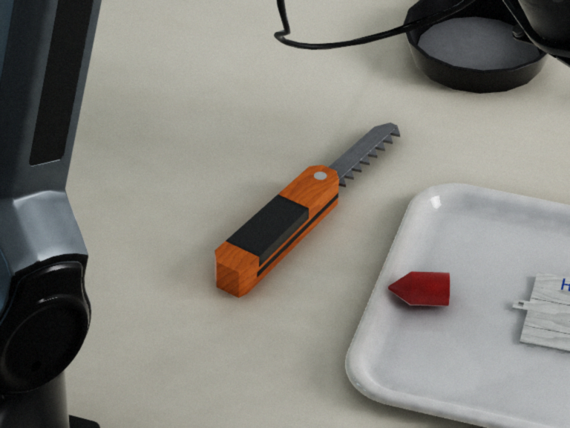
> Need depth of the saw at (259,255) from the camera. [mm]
Roughly 1177 millimeters.
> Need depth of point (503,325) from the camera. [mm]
Roughly 1160 millimeters.
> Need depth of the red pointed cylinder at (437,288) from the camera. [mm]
Roughly 1158 millimeters.
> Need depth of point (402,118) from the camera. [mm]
Roughly 1317 millimeters.
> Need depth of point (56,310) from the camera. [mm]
Roughly 912 millimeters.
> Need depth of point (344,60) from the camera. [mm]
Roughly 1366 millimeters.
